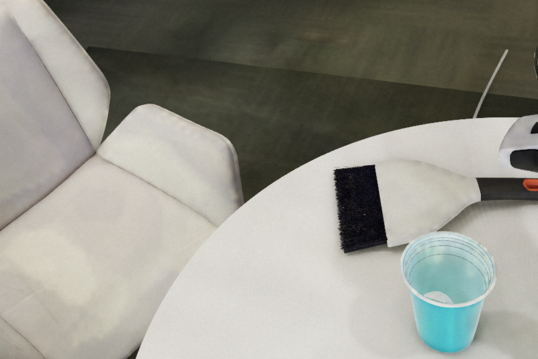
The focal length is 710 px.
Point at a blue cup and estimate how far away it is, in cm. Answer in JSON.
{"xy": [454, 331], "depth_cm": 74.8}
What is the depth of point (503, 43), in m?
2.341
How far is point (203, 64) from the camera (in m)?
2.577
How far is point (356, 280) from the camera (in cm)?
87.9
